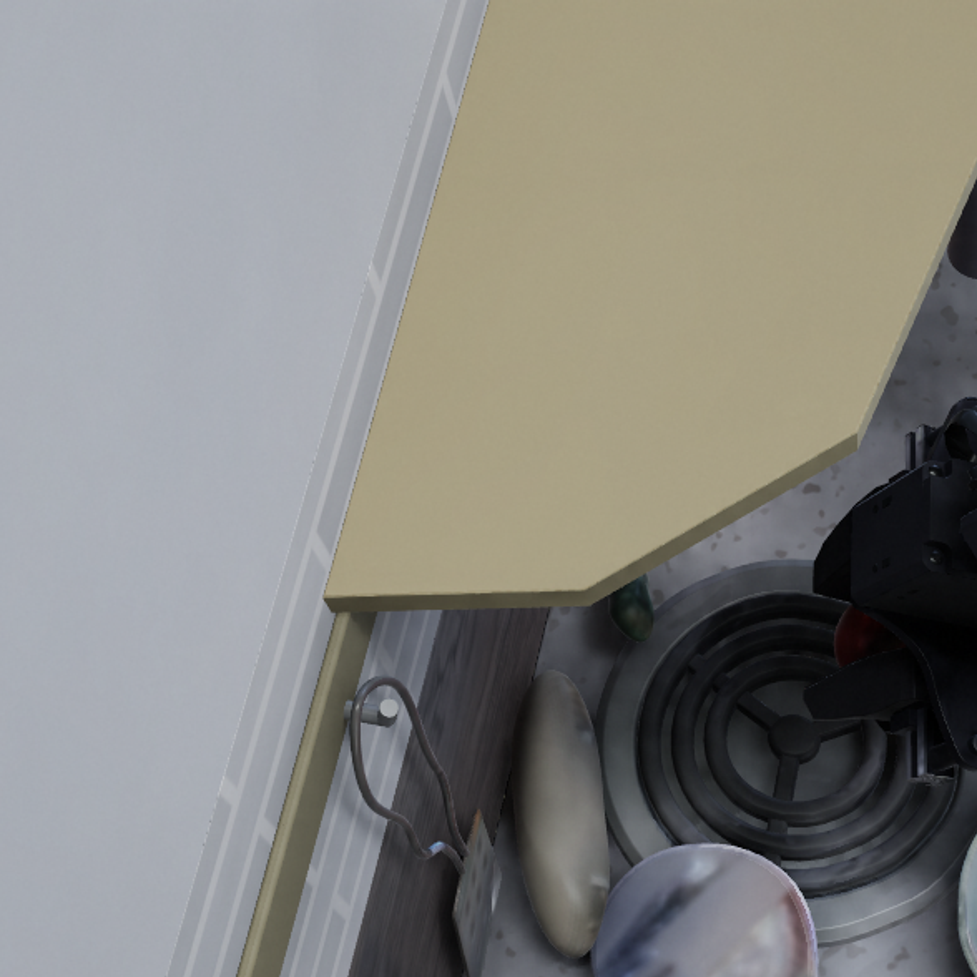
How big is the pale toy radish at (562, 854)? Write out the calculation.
True size ≈ 9.5 cm
Edge pixels: (545, 671), (573, 958)
Size in the image = √((573 − 545)² + (958 − 671)²) = 288 px
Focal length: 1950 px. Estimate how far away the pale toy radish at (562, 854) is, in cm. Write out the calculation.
Depth = focal length × true size / size in the image = 1950 × 9.5 / 288 = 64.3 cm
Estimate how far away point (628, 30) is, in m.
0.48
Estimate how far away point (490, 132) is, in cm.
47.7
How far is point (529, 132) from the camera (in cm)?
47.4
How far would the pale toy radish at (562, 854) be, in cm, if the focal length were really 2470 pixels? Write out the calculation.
Depth = focal length × true size / size in the image = 2470 × 9.5 / 288 = 81.5 cm
